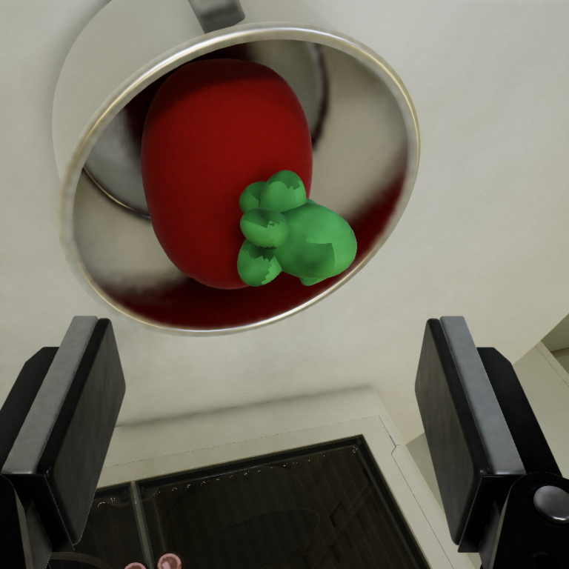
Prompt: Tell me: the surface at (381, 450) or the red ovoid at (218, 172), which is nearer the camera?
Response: It looks like the red ovoid at (218, 172) is nearer.

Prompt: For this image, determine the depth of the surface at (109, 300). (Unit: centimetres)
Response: That's 23.1 centimetres.

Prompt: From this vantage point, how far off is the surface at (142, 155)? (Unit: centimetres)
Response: 23.8 centimetres or so.

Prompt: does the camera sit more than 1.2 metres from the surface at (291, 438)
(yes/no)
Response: No

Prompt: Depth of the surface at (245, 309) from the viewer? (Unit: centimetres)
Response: I'd say 28.1 centimetres.

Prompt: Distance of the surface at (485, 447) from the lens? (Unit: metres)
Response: The camera is 0.088 metres from the surface at (485, 447).

